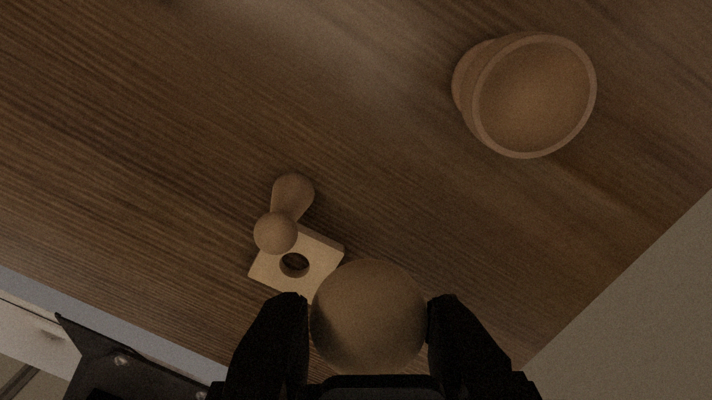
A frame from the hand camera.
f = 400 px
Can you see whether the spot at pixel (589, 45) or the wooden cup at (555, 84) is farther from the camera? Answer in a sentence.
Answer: Between the spot at pixel (589, 45) and the wooden cup at (555, 84), the more distant from the lens is the spot at pixel (589, 45).
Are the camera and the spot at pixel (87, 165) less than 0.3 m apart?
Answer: yes
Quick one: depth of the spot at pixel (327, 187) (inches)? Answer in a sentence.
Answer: Measured from the camera, the spot at pixel (327, 187) is 9.1 in away.
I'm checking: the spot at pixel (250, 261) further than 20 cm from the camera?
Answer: yes
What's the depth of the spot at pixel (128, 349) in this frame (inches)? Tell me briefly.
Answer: The depth of the spot at pixel (128, 349) is 11.7 in.
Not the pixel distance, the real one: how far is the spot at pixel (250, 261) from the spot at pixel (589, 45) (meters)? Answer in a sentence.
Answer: Taking depth into account, the spot at pixel (250, 261) and the spot at pixel (589, 45) are 0.221 m apart.
